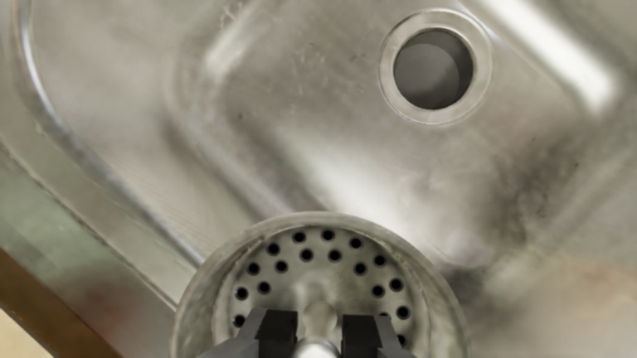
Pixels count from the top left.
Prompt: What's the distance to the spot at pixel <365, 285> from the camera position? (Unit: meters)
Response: 0.090 m.

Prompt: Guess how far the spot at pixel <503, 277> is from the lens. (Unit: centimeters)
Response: 25.8 cm.

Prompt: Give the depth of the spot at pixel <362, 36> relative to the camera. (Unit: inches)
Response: 10.7 in.

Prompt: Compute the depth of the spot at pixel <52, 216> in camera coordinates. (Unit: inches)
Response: 5.5 in.

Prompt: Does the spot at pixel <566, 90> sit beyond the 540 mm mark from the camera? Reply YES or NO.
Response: NO.

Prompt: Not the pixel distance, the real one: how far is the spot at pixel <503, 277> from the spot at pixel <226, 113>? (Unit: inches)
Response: 13.1 in.

